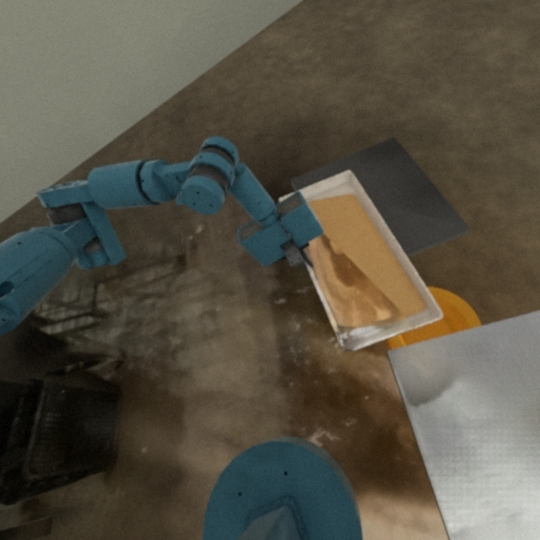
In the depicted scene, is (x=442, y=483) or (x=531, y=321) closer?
(x=442, y=483)

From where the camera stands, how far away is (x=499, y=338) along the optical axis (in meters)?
0.536

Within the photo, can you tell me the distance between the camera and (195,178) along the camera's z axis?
0.368 metres

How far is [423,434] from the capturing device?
0.501 m

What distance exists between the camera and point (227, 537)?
1010 mm

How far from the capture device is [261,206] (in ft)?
1.577

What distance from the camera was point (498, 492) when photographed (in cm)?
44.9

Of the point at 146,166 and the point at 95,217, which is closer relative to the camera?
the point at 146,166

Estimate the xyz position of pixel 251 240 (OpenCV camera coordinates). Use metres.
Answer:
(-0.035, -0.054, 0.531)

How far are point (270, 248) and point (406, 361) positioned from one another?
0.341 metres

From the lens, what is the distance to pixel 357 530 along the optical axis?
3.080 ft

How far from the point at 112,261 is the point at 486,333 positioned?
2.354 ft

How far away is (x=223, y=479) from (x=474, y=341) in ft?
3.357

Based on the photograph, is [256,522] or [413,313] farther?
[256,522]

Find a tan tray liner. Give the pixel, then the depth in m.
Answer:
(362, 281), 0.604 m

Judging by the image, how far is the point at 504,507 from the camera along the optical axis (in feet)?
1.444

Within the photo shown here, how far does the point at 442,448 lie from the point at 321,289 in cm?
34.2

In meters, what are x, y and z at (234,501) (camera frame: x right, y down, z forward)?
(-0.128, 0.844, 1.050)

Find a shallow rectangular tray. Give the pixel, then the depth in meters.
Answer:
(347, 342), 0.562 meters
